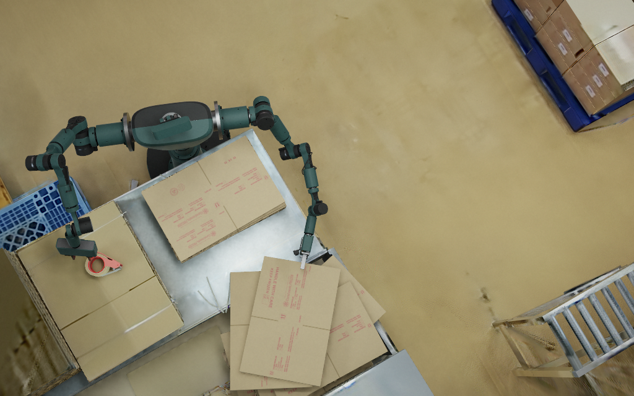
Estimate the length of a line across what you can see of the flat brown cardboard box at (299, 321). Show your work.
Real size ~ 36.4 cm
Opposite edges: (252, 313), (330, 327)
Size in the image = sqrt((330 - 252)**2 + (327 - 313)**2) = 79 px
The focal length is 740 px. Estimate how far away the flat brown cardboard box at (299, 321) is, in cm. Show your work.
Distance from the camera = focal length * real size / size in the image = 740 * 36.4 / 79 = 341.0 cm
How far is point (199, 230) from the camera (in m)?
3.322
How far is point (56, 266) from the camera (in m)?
3.276
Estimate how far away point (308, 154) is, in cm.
342.1
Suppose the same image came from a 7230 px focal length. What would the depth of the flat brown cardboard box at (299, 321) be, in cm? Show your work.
Distance from the camera = focal length * real size / size in the image = 7230 * 36.4 / 79 = 3331.3 cm
